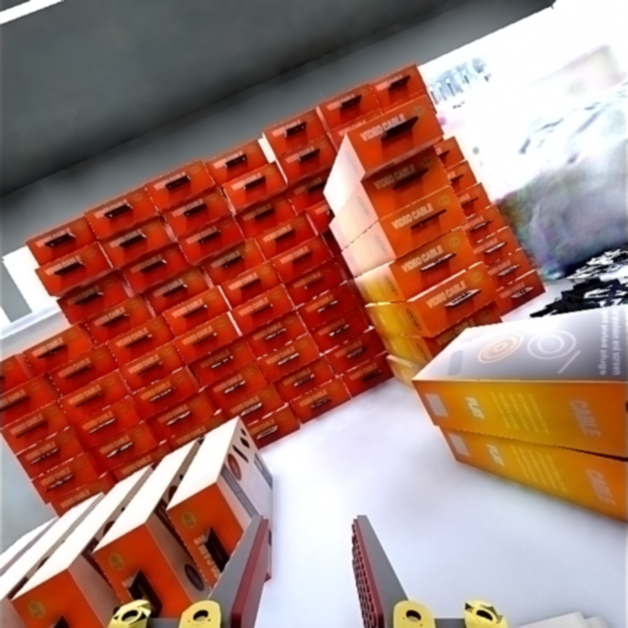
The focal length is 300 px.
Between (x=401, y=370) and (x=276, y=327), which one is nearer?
(x=401, y=370)

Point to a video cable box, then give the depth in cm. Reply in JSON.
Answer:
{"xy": [446, 311], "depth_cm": 33.3}

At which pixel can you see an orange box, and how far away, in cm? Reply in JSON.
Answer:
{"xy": [514, 371], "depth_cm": 19.4}

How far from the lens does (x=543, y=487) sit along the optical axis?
207 mm

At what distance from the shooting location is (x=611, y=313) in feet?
0.66

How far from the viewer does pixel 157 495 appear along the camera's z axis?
284 mm

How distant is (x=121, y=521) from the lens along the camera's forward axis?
267mm

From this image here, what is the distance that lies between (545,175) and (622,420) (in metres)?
0.54

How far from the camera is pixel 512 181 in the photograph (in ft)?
1.80

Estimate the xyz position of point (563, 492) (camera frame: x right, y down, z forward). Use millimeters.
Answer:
(163, 116, 195)

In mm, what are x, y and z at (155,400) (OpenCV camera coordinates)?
(-257, 141, 486)

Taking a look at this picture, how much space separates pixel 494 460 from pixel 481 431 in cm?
3.5

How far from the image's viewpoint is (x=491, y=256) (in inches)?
21.29

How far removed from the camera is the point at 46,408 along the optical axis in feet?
1.56

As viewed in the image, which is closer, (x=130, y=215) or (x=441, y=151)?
(x=130, y=215)

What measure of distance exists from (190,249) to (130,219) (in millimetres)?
99

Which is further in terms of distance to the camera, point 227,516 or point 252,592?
point 227,516

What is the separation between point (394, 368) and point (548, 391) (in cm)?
31.1

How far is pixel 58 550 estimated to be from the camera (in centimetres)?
27.5
